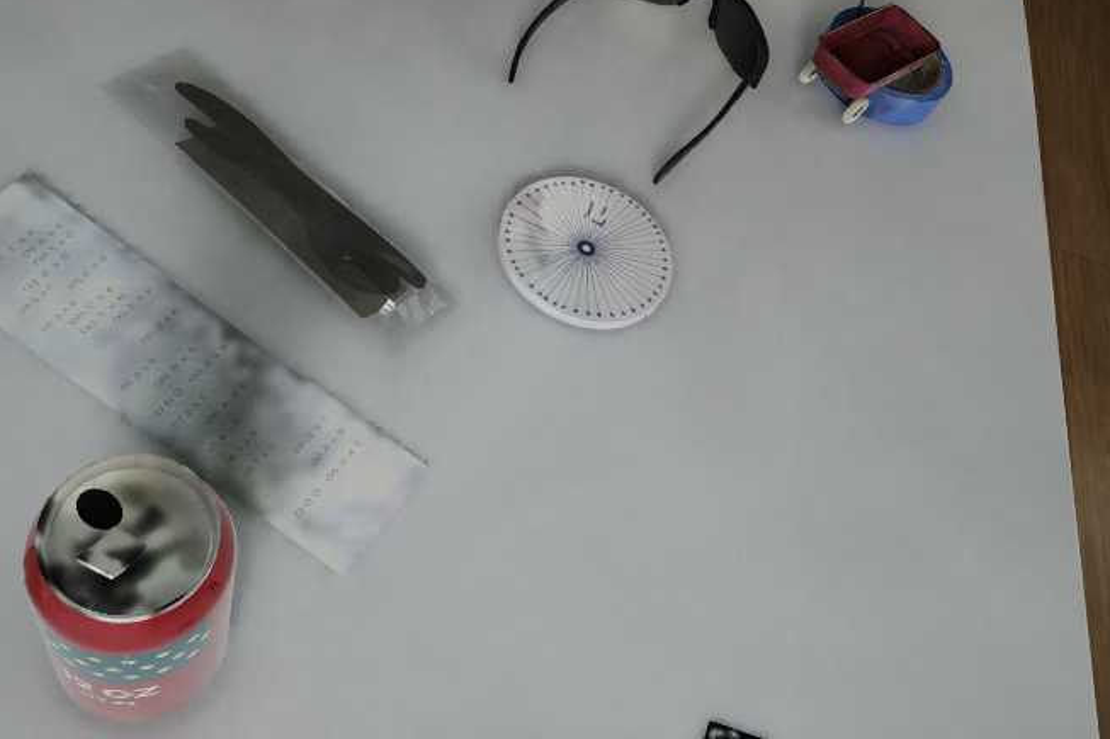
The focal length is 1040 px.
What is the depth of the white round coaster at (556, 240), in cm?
58.9
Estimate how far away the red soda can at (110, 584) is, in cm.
31.8
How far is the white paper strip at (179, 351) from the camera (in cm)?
52.4
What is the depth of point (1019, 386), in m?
0.632
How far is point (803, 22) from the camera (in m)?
0.775
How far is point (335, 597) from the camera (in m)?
0.455
